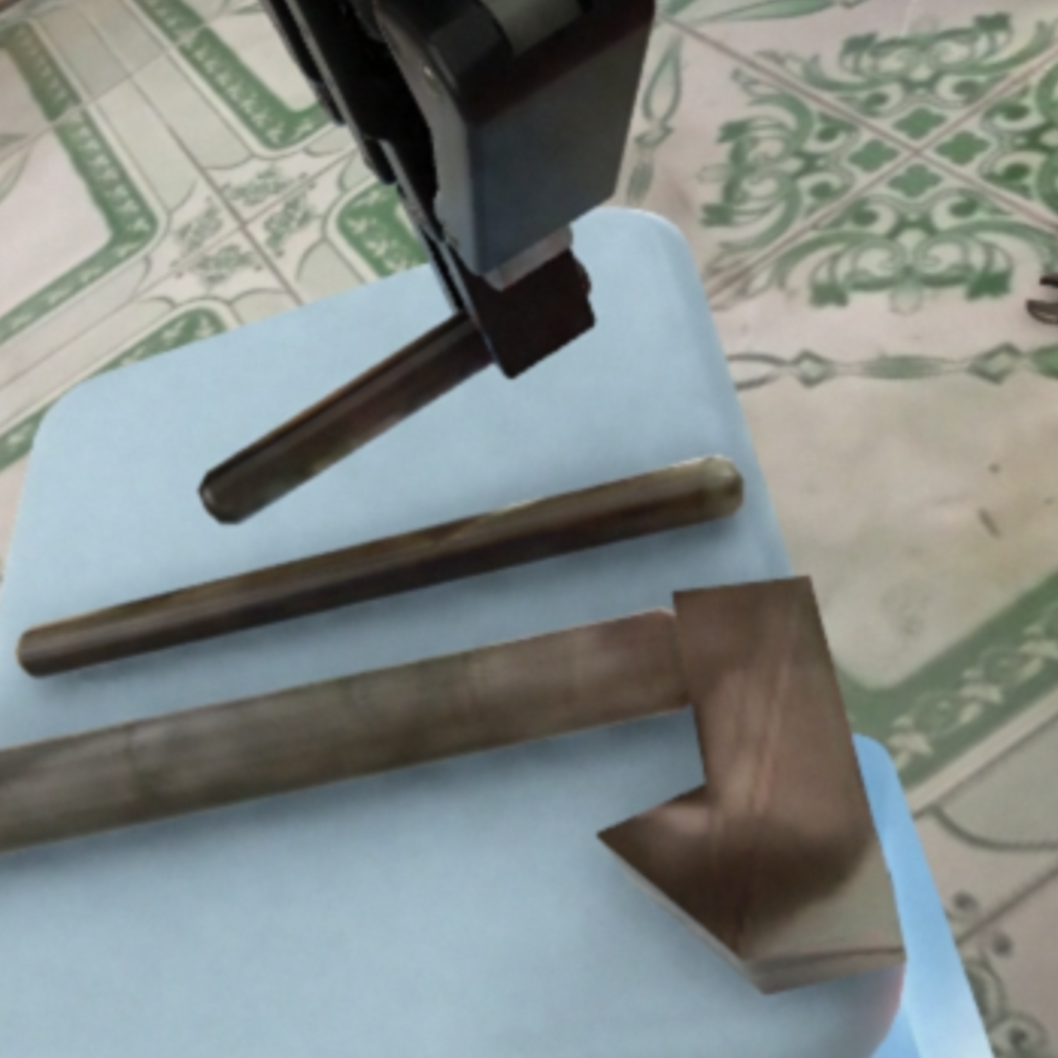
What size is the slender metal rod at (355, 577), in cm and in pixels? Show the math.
Real size ~ 19.2 cm
Opposite edges: (18, 661), (745, 480)
Apparent size = sqrt((745 - 18)**2 + (661 - 480)**2) = 749 px
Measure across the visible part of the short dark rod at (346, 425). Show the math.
Real size ~ 1.2 cm
Opposite edges: (327, 396), (360, 447)
Apparent size = sqrt((360 - 327)**2 + (447 - 396)**2) = 61 px
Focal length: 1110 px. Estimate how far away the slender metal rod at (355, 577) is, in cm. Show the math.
Distance from the camera = focal length * real size / apparent size = 1110 * 19.2 / 749 = 28.5 cm
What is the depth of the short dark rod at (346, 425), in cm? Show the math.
Distance from the camera = focal length * real size / apparent size = 1110 * 1.2 / 61 = 21.8 cm
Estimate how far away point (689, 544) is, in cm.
25.9
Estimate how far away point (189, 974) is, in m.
0.241
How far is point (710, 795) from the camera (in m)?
0.197
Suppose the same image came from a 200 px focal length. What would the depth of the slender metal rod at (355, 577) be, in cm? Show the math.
Distance from the camera = focal length * real size / apparent size = 200 * 19.2 / 749 = 5.1 cm
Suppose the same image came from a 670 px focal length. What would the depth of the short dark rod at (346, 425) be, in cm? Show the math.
Distance from the camera = focal length * real size / apparent size = 670 * 1.2 / 61 = 13.2 cm
